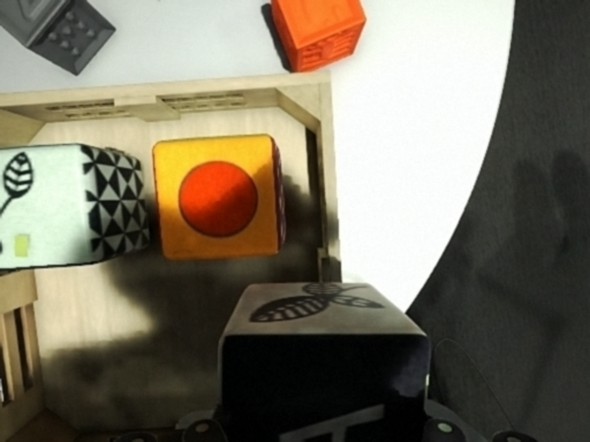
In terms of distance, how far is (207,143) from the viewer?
200 millimetres

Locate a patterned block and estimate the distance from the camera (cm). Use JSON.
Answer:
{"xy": [240, 207], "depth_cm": 20.1}

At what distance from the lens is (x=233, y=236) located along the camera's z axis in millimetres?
203

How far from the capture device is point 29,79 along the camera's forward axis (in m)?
0.277

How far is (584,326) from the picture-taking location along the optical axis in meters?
1.044

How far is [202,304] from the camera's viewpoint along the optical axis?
0.936 feet

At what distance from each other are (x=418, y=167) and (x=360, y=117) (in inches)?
2.69

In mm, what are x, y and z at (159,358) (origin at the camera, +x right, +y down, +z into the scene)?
(-123, 125, 289)

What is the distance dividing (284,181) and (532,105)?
1093 millimetres

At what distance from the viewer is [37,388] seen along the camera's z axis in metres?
0.285

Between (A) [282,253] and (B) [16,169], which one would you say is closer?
(B) [16,169]

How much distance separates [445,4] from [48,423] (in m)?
0.505

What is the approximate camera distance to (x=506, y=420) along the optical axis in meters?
1.066

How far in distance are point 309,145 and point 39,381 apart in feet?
1.057

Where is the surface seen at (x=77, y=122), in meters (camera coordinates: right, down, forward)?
(-0.188, -0.085, 0.275)

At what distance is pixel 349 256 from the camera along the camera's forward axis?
288 mm

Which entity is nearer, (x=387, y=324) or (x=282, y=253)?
(x=387, y=324)

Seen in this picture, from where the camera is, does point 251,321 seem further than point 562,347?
No
